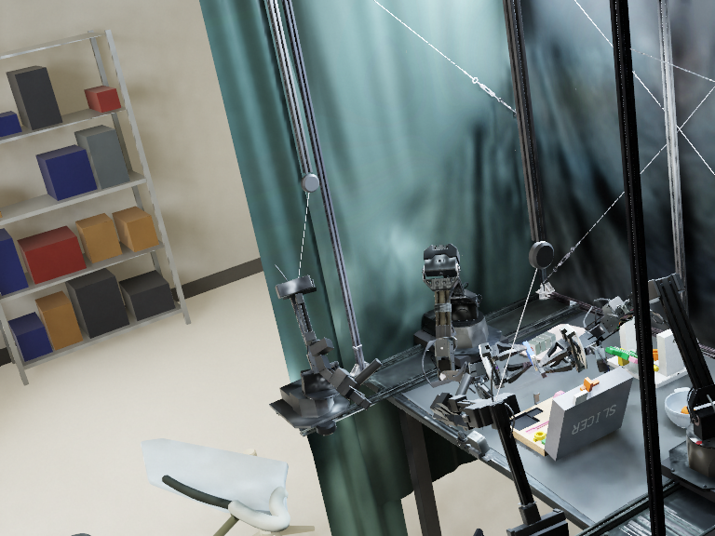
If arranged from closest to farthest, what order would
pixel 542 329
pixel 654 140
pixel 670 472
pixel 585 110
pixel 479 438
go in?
pixel 670 472, pixel 479 438, pixel 654 140, pixel 585 110, pixel 542 329

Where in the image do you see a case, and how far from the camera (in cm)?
[592, 416], 210.4 cm

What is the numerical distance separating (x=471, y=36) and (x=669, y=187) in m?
0.76

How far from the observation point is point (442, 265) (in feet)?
7.94

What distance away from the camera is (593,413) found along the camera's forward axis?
209.9cm

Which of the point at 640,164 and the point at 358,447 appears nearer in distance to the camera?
the point at 640,164

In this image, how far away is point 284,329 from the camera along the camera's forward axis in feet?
8.68

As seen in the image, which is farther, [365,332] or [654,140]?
[365,332]

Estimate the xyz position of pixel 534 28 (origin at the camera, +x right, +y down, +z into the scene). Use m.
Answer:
(0.539, -0.728, 2.679)

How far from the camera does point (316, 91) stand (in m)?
2.48

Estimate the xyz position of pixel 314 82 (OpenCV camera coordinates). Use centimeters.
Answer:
(-12.1, -52.1, 247.3)

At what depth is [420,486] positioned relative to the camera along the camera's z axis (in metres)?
2.87

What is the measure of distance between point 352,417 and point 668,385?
0.97m

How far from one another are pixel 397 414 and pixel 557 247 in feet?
2.51

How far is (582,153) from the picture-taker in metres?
2.68

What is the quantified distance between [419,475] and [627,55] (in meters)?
1.79

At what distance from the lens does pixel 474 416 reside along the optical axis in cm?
172.1

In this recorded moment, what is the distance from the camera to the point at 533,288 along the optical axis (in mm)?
3034
